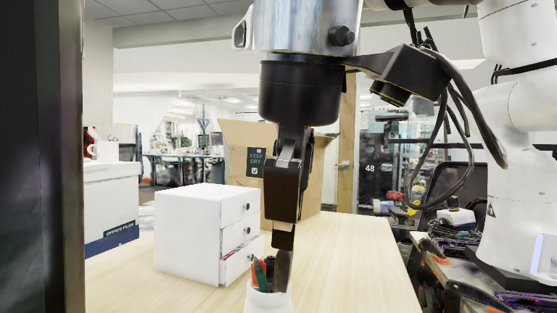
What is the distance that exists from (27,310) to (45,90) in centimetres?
8.5

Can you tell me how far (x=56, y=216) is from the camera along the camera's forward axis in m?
0.103

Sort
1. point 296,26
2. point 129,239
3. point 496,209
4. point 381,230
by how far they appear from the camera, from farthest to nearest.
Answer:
1. point 129,239
2. point 381,230
3. point 496,209
4. point 296,26

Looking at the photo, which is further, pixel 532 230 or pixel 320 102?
pixel 532 230

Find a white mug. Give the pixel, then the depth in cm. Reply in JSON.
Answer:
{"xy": [106, 155], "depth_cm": 100.4}

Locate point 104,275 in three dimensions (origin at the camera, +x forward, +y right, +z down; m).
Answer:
(0.524, -0.342, 0.234)

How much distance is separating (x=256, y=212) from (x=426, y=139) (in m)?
0.883

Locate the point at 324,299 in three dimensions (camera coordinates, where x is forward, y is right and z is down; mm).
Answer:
(469, 81, 251)

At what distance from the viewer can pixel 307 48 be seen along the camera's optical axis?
18.9 centimetres

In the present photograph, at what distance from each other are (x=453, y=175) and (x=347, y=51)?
132.2 cm

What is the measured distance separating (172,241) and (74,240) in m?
0.459

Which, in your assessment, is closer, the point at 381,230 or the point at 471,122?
the point at 471,122

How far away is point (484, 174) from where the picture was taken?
1209mm

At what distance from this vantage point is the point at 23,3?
0.093 meters

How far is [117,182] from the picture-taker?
0.958 metres

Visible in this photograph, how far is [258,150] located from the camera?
84.3 centimetres

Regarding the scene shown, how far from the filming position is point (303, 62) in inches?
7.84

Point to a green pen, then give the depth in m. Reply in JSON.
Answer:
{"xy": [260, 272], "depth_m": 0.294}

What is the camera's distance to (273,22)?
192 mm
